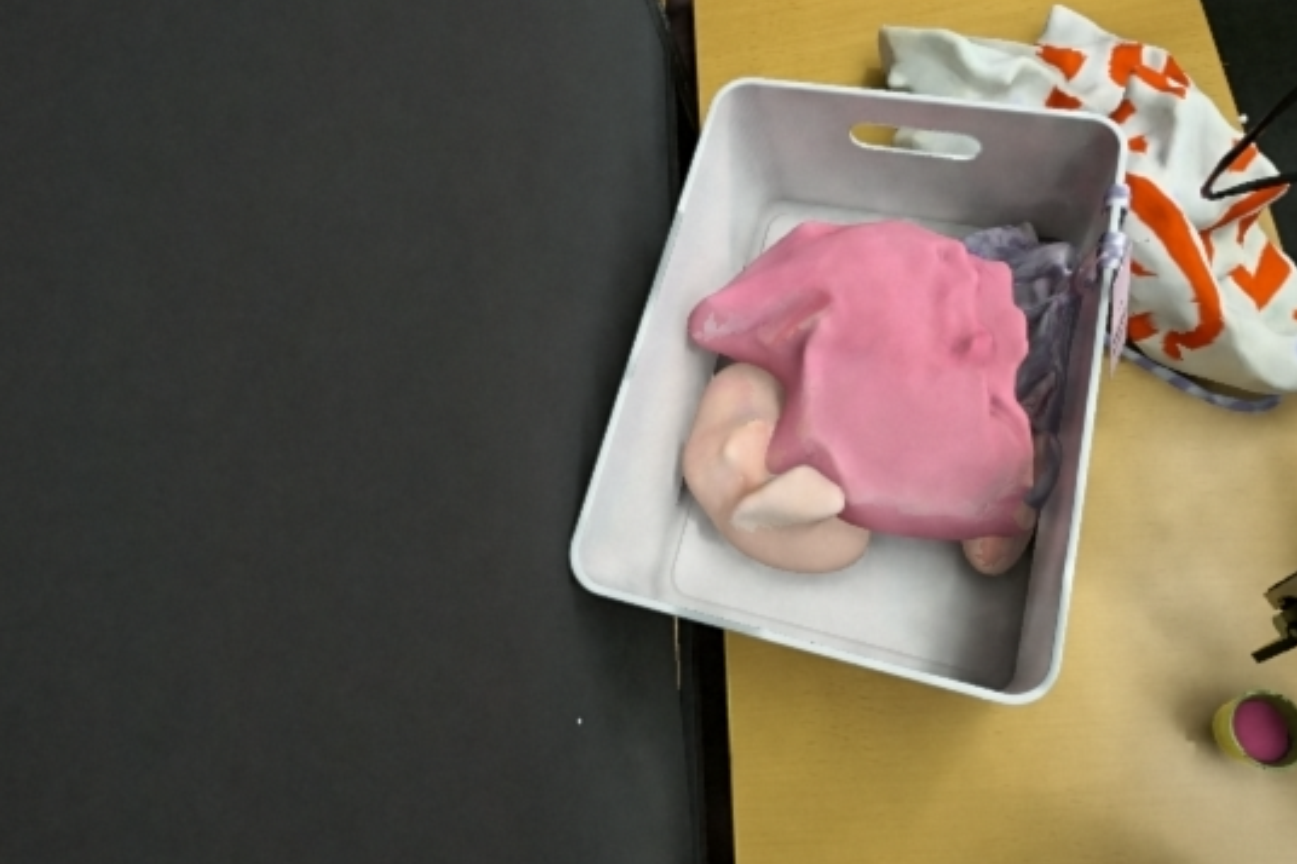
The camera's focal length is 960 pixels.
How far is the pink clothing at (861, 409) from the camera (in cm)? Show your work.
Physical span: about 20.9 cm
Endpoints: (851, 225), (868, 529)
Span in pixels = sqrt((868 - 851)^2 + (529 - 225)^2) = 304 px
Depth = focal length * physical span / span in pixels = 960 * 20.9 / 304 = 66.0 cm
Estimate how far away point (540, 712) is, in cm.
52.8
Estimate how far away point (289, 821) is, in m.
0.279
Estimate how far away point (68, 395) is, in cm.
22.3
